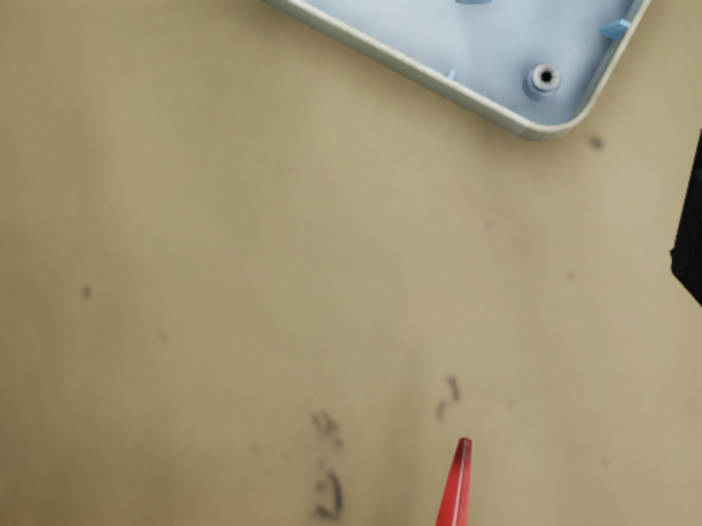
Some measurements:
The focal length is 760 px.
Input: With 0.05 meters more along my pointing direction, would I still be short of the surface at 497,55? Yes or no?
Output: Yes.
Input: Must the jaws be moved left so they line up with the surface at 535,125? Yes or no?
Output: No.
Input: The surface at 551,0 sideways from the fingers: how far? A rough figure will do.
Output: 0.06 meters right.
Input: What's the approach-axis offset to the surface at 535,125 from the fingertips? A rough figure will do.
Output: ~0.10 meters.
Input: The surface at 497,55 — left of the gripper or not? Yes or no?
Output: No.
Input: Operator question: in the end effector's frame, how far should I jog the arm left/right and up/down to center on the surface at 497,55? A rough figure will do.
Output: 0.05 meters right, then 0.01 meters down.
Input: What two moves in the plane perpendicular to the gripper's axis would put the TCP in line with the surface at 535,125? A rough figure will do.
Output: 0.05 meters right, then 0.02 meters down.
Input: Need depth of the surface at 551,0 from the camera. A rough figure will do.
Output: ~0.20 meters.
